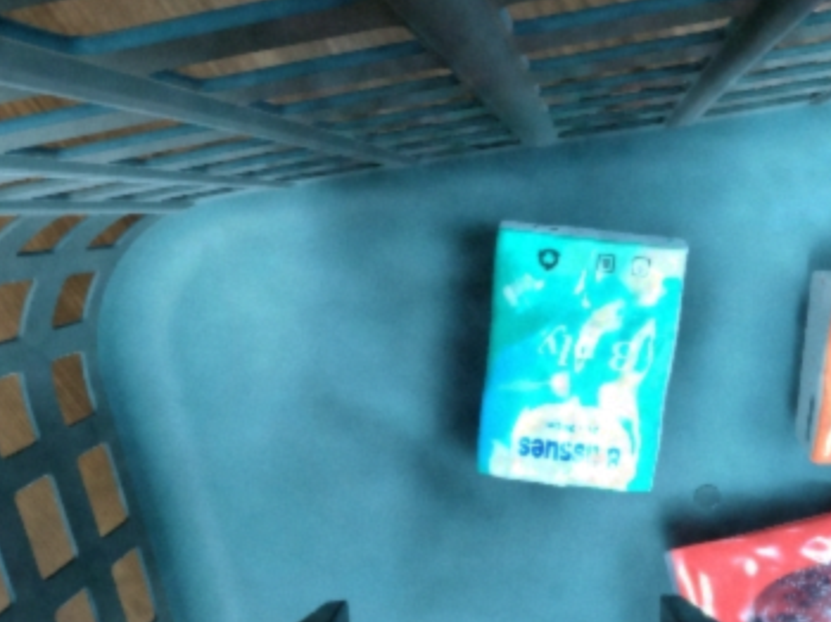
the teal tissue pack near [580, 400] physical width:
50 mm
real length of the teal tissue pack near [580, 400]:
71 mm
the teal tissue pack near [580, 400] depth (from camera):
210 mm
